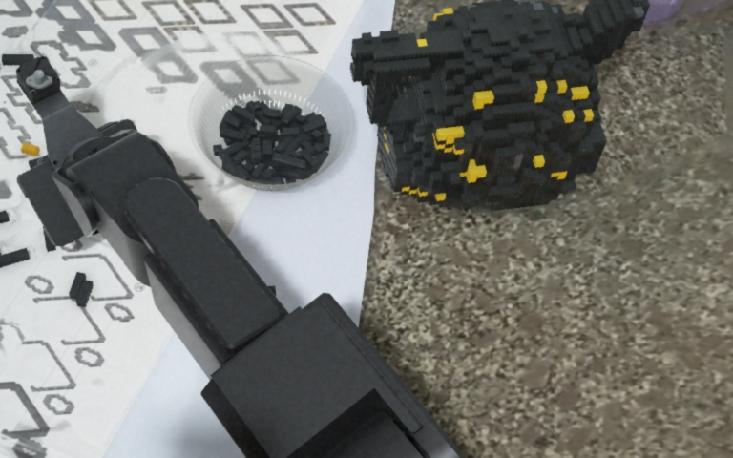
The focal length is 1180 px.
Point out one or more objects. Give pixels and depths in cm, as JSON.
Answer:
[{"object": "round black model", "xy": [457, 134], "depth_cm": 97.3}]

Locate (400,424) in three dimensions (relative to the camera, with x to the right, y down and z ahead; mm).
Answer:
(21, 122, 739)

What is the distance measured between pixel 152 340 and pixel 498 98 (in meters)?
0.346

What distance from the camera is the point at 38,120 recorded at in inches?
42.88

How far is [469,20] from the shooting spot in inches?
37.64

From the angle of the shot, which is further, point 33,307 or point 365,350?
point 33,307

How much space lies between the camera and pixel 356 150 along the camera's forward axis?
1.090 meters

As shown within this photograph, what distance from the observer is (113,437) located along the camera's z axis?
93.0 centimetres

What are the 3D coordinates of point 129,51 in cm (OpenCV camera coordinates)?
(-22.9, -17.2, 114.1)

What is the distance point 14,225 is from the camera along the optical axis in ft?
3.371

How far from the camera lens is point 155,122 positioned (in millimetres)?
1097

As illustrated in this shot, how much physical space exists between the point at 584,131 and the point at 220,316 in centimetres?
39.4

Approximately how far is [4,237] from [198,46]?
0.270 metres

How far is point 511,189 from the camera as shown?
3.402ft

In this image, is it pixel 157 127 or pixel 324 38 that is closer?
pixel 157 127

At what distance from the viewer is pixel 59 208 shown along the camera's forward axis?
3.064 feet

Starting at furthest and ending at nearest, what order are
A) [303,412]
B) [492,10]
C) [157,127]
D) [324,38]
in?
1. [324,38]
2. [157,127]
3. [492,10]
4. [303,412]
